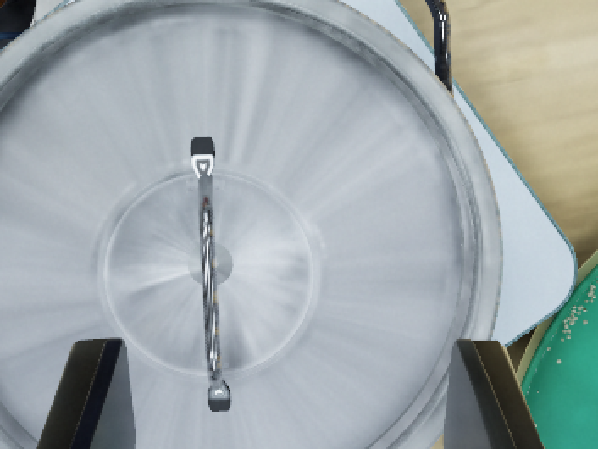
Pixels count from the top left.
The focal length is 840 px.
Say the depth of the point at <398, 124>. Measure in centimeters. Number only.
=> 17.2
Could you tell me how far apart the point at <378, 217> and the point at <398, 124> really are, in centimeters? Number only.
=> 2.0
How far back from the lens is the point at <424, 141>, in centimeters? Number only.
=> 17.4
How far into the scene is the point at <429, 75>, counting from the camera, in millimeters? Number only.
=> 166
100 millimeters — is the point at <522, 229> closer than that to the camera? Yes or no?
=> No
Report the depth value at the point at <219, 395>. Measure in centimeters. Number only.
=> 17.5
